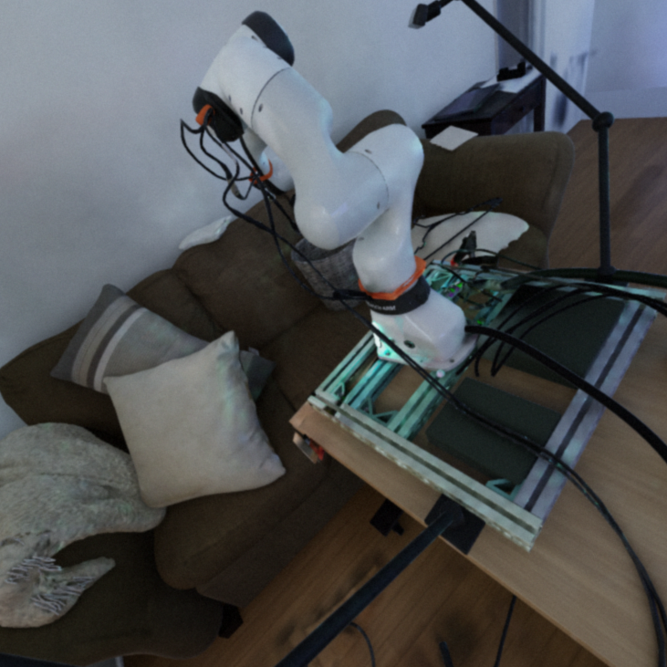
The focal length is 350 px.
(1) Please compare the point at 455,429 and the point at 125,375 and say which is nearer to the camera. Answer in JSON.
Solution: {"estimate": "point at 455,429"}
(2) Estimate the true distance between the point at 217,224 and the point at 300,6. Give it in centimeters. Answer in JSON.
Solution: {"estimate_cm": 98.0}
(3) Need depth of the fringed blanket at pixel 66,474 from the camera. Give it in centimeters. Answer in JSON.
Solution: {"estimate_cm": 91.3}
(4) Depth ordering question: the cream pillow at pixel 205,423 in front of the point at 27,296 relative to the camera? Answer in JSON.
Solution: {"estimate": true}
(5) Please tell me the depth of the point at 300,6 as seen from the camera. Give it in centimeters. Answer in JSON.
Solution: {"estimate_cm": 147.0}
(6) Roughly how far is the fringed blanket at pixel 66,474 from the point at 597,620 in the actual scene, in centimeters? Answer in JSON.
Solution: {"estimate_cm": 116.2}
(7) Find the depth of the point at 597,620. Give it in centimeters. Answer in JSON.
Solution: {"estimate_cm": 40.3}
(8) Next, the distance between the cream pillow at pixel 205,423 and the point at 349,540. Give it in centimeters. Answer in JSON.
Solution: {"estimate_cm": 71.8}
